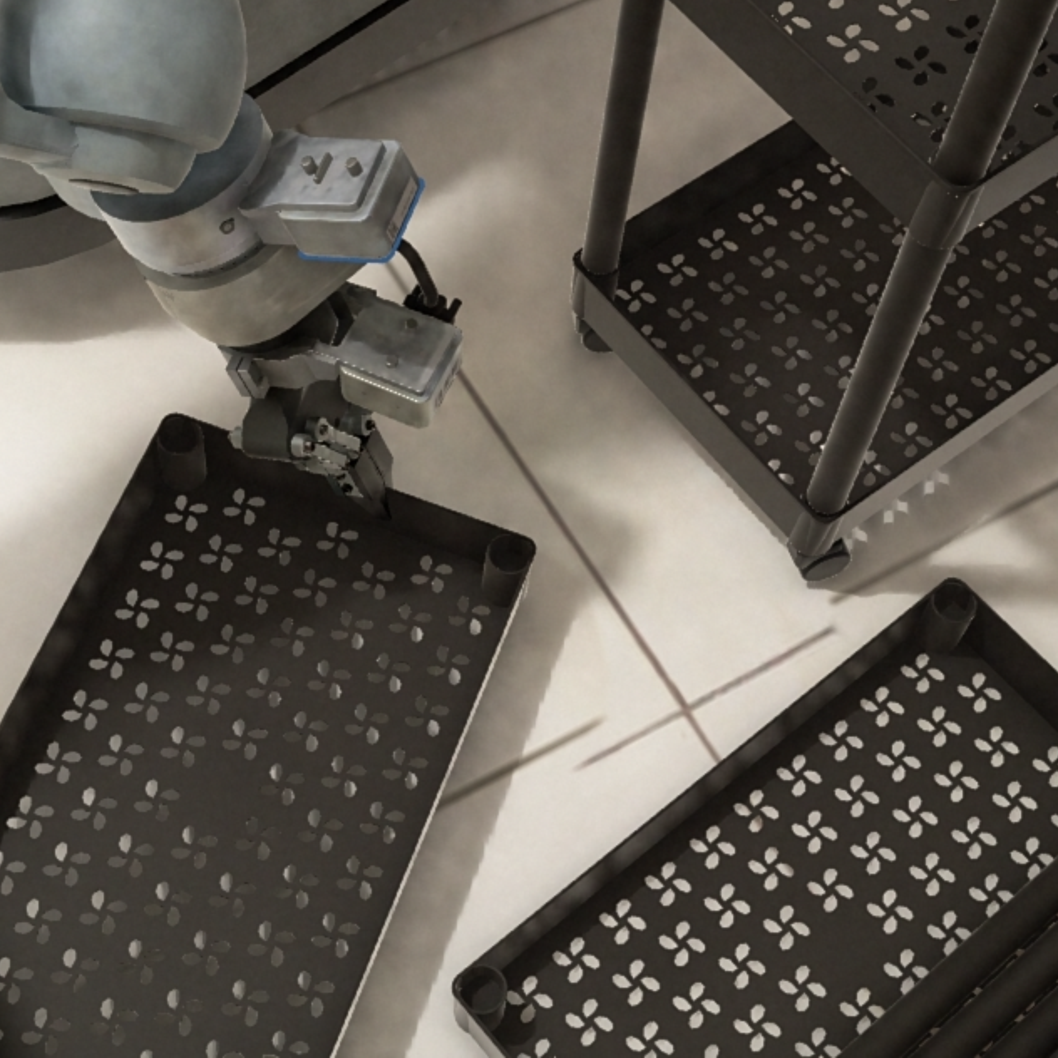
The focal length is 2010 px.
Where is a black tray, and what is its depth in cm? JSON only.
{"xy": [487, 551], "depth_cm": 95.3}
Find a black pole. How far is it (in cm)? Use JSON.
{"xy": [1022, 39], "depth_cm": 66.5}
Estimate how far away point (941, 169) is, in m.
0.732
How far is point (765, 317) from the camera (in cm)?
104.8
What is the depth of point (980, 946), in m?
0.905
